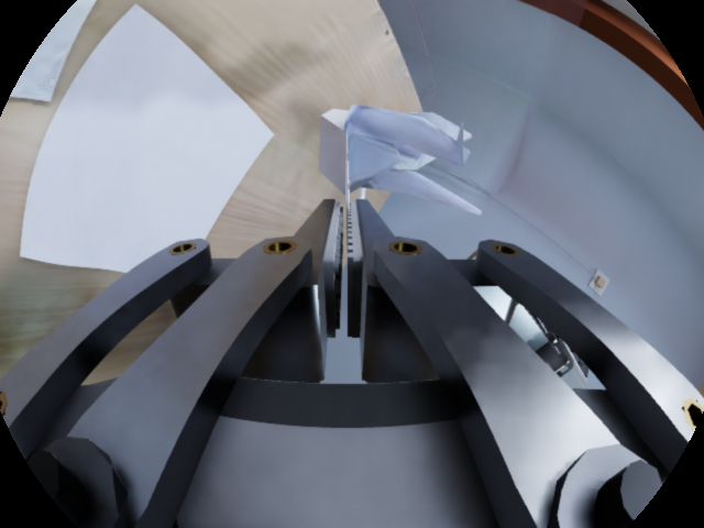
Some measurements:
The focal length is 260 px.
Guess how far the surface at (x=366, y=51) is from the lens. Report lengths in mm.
270
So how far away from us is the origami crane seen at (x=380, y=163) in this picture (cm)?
12.0
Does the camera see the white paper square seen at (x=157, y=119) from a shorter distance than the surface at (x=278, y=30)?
Yes
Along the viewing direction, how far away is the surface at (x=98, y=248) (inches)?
6.2
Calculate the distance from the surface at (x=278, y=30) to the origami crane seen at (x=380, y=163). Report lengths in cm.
19.8
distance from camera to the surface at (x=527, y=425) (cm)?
1.4
